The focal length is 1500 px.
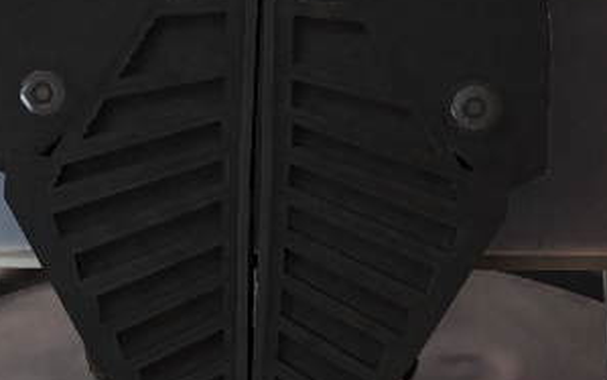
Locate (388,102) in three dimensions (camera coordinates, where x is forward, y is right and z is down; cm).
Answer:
(15.4, 0.9, -0.9)

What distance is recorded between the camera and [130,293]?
15.9cm

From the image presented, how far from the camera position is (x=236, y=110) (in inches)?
6.05

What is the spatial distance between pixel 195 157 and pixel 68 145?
13 mm

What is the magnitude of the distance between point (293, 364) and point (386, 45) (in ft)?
0.12

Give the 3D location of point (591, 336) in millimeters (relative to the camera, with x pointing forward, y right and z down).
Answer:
(223, 43, 22)

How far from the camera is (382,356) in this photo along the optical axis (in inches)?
6.25

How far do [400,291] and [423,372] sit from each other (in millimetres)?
65

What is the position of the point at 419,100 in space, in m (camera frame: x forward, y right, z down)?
(0.154, 0.012, -0.009)

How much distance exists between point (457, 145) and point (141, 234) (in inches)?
1.35

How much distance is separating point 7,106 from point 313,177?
0.03 metres

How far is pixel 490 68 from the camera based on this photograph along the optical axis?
0.502ft

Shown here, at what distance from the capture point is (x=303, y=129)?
0.15 meters

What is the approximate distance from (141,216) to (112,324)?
1.2 cm

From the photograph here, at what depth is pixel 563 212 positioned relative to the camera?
19.0 centimetres

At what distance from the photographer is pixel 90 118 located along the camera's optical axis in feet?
0.50

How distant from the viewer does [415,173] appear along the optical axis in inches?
6.15

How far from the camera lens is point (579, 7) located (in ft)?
0.65
